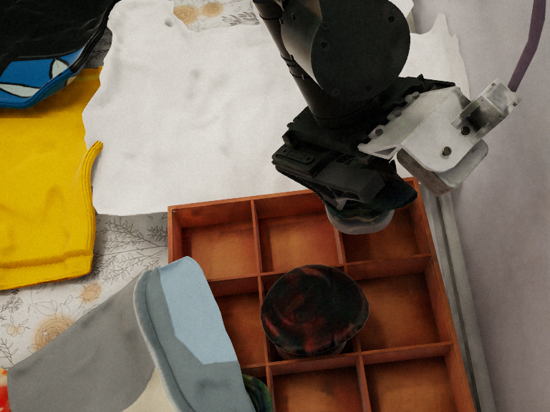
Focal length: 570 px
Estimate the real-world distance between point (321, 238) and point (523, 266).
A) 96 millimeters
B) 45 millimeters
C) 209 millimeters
C) 209 millimeters
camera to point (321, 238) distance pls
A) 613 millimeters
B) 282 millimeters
A) 613 millimeters
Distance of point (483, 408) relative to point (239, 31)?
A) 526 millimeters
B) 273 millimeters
A) 526 millimeters
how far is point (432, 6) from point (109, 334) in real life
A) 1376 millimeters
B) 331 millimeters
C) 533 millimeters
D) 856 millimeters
C) 533 millimeters
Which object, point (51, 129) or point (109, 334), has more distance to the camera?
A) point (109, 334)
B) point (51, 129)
B) point (51, 129)
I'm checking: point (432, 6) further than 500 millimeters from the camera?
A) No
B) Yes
B) Yes
